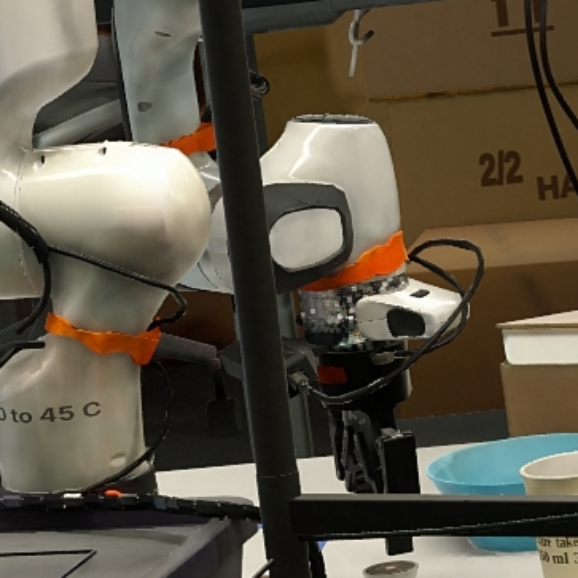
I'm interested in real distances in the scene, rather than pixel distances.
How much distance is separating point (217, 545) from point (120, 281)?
0.299 metres

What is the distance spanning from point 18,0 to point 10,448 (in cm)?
33.3

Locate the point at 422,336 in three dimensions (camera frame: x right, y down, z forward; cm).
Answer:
(10.5, 3.7, 369.6)

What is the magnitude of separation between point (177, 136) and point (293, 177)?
0.114m

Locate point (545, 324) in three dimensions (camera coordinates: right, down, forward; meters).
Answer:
(0.224, 0.031, 4.123)

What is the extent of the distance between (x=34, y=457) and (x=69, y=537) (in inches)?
6.40

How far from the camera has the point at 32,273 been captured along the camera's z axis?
3450 mm

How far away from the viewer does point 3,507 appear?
11.014 feet

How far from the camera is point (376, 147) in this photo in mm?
3703

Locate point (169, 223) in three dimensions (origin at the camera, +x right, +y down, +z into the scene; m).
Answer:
(-0.087, -0.047, 3.419)

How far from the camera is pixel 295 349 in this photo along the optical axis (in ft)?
12.143

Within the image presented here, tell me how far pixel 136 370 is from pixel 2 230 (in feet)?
0.490

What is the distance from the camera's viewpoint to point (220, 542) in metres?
3.214

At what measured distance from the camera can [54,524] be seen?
3.345m

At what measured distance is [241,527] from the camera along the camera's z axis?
325.9 centimetres

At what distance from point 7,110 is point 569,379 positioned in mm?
837

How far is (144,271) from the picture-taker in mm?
3433

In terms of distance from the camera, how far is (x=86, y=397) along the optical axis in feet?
11.351
